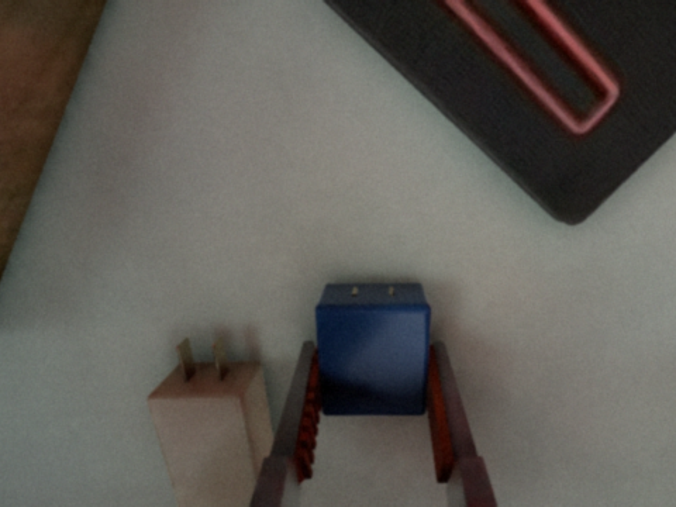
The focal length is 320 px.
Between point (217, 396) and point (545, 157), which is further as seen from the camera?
point (217, 396)

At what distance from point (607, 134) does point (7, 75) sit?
0.549 feet

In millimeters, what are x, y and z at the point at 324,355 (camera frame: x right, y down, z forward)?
(-3, 33, 105)

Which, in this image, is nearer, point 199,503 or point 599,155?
point 599,155

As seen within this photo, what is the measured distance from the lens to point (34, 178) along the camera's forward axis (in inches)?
4.70

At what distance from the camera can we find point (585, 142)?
9.0 cm

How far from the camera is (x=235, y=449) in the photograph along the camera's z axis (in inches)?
4.78

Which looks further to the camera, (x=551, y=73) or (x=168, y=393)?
(x=168, y=393)

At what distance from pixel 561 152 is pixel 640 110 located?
0.025 m

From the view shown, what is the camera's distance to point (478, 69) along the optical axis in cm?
8.9

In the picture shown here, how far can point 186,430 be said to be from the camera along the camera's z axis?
4.76 inches

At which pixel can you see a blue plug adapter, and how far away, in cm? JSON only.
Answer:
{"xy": [364, 358], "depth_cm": 10.4}

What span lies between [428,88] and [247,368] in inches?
4.62

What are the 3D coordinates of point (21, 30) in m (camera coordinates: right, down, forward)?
(-0.077, -0.055, 0.090)

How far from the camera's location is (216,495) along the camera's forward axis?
0.129 metres

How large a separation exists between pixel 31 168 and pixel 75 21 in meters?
0.048

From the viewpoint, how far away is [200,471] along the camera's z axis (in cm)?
12.6

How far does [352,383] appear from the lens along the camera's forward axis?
10.7 centimetres
